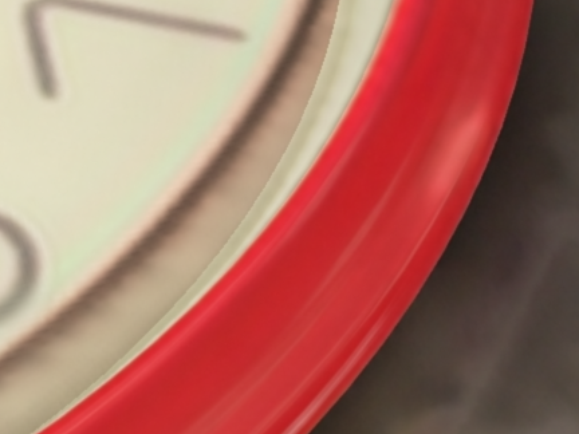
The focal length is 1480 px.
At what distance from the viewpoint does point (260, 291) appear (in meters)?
0.149

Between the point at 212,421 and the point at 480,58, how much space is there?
0.057 m

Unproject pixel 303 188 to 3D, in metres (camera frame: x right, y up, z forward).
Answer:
(0.001, 0.003, 0.155)

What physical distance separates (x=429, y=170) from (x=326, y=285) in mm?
20

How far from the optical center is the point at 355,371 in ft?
0.497

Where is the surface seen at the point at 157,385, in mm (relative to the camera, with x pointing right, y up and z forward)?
(-13, -16, 141)

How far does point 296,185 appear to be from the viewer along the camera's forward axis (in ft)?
0.523

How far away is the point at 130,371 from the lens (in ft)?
0.462

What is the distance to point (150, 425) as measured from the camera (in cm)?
14.1

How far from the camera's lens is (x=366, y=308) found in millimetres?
152

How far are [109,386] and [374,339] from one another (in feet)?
0.095

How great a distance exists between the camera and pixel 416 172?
16.3 centimetres

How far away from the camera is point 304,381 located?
0.147 m

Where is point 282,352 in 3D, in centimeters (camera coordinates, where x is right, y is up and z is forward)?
(-0.1, -1.4, 14.9)

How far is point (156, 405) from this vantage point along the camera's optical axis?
141mm
